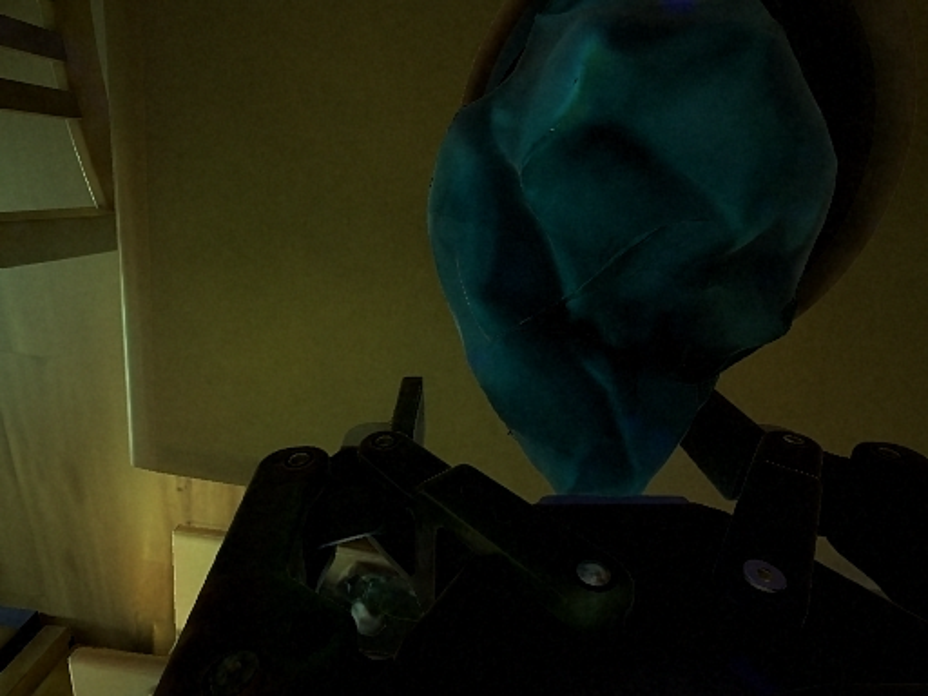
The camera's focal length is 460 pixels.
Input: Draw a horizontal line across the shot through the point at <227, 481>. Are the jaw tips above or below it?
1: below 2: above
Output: 2: above
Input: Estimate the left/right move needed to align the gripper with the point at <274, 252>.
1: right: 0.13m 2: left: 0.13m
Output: 2: left: 0.13m
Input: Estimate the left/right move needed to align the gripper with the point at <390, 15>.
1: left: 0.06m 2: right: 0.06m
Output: 1: left: 0.06m
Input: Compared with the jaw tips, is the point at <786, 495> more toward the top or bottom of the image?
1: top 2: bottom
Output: 2: bottom
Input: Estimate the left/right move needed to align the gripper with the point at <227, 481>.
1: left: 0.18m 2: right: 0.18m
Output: 1: left: 0.18m
